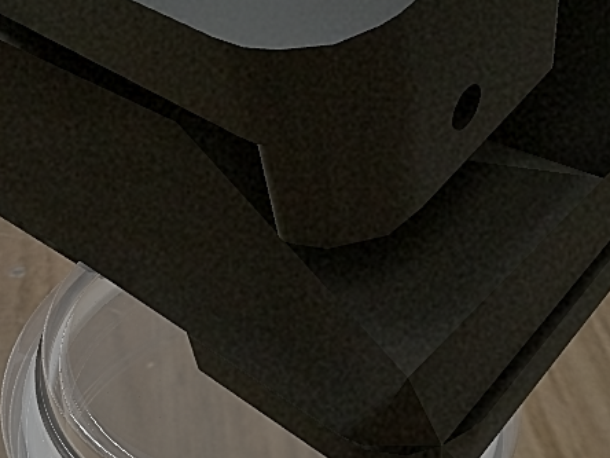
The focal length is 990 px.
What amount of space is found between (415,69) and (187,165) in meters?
0.019

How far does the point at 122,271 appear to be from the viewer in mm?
69

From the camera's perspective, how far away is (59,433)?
13.8cm

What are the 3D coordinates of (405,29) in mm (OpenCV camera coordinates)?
(4, -8, 43)

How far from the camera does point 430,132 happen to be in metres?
0.049

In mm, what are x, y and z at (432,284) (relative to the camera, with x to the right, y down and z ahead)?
(7, 3, 55)

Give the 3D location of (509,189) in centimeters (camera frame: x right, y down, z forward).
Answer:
(1.2, -0.2, 5.9)

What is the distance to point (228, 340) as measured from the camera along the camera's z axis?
6.4 cm

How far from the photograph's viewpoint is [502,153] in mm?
62

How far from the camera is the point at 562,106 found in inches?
2.71

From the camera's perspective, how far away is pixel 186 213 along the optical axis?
0.201 feet

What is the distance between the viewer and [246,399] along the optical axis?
0.068 metres

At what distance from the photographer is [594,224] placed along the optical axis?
0.063m

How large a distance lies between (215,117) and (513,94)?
17 mm
